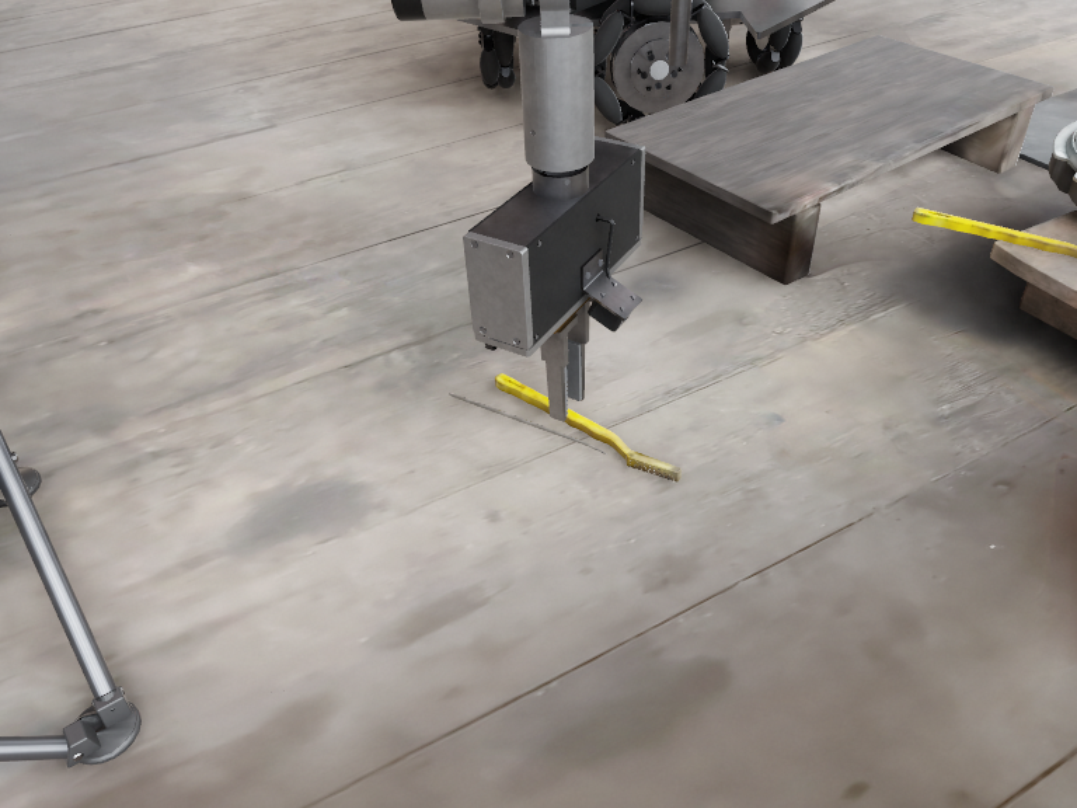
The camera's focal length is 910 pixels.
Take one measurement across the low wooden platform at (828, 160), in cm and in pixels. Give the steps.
Actual size ≈ 46.2 cm
Edge pixels: (662, 219), (1047, 84)
Apparent size = √((1047 - 662)² + (219 - 84)²) = 408 px
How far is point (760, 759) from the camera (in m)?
0.51
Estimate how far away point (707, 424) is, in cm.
73.1
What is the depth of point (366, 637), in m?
0.59
